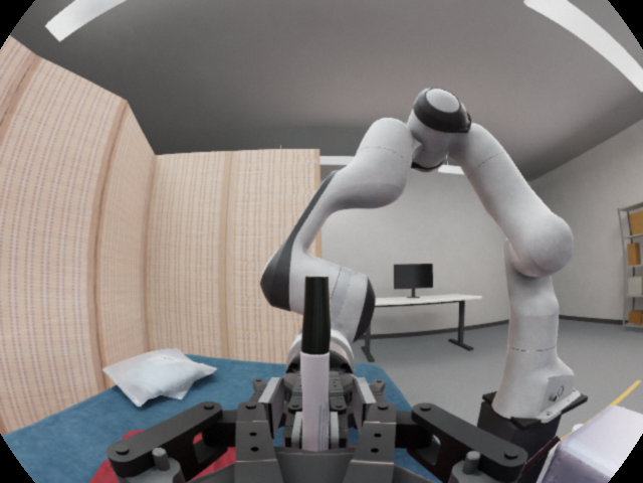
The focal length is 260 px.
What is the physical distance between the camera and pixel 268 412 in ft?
0.335

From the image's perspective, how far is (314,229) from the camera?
1.354 ft

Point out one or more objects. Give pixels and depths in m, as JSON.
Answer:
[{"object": "white plastic bag", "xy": [148, 373], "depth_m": 0.454}]

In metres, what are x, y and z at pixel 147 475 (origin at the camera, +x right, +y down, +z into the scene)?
(-0.055, 0.074, 0.043)

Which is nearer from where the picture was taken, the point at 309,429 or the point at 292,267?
the point at 309,429

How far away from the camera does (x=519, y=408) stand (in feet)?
1.021

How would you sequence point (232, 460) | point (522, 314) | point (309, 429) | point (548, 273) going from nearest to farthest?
point (309, 429), point (232, 460), point (548, 273), point (522, 314)

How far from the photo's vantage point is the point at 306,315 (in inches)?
5.62

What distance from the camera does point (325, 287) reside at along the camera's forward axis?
0.145 m

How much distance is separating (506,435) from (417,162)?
604mm

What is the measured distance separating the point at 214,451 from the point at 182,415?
0.074 feet

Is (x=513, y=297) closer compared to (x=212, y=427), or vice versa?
(x=212, y=427)

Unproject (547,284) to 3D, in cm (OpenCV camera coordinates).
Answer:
(45.8, 8.7, 37.7)

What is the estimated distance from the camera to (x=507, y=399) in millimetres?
341

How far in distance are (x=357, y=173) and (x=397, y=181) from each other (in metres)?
0.071

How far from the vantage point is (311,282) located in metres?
0.145

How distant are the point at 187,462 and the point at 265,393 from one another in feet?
0.181

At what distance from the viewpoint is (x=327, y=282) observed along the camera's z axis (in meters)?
0.147
